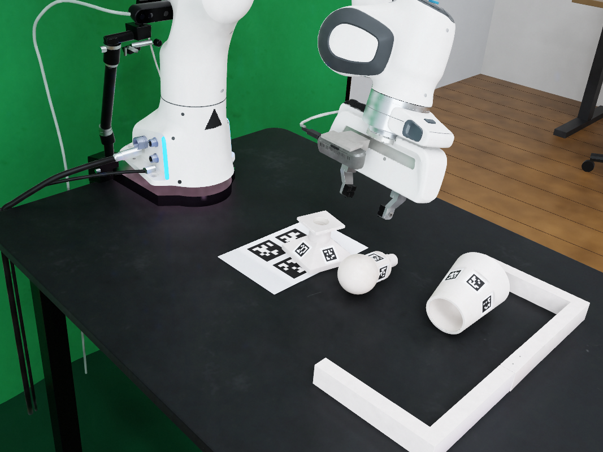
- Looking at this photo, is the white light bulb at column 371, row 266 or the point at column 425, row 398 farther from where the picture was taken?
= white light bulb at column 371, row 266
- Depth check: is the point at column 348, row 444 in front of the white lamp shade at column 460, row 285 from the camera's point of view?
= yep
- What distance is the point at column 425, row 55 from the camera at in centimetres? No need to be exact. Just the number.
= 89
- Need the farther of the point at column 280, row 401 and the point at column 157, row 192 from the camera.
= point at column 157, row 192
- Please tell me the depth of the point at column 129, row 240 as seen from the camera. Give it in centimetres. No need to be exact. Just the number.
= 107
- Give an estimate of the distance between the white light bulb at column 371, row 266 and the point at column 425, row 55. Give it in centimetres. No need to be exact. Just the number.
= 30
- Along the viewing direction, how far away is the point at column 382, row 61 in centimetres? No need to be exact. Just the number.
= 91
